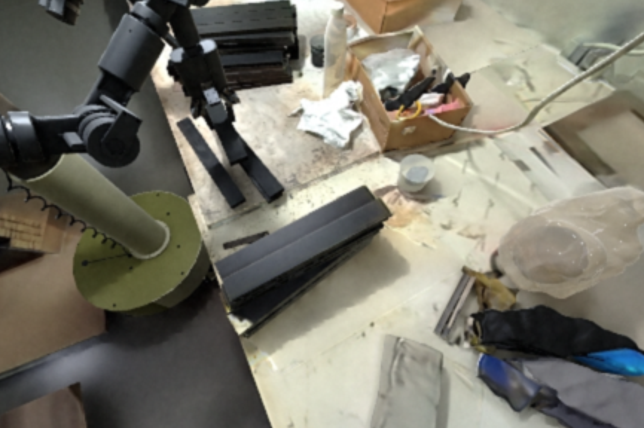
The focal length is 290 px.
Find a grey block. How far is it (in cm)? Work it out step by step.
Position in the image: (412, 376)
Endpoints: (378, 395), (438, 405)
Size in the image = sqrt((438 - 378)^2 + (405 - 395)^2) = 61 px
Real size ≈ 11.2 cm
Depth = focal length * real size / size in the image = 290 * 11.2 / 61 = 53.2 cm
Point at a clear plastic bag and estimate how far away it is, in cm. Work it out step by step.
Position in the image: (549, 262)
Endpoints: (565, 198), (601, 280)
Size in the image = sqrt((601 - 565)^2 + (280 - 198)^2) = 90 px
Real size ≈ 17.5 cm
Depth = focal length * real size / size in the image = 290 * 17.5 / 90 = 56.4 cm
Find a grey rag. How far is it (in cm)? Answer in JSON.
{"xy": [617, 406], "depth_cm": 54.3}
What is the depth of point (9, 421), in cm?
127.1
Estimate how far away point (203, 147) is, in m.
0.916
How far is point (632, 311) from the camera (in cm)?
65.6
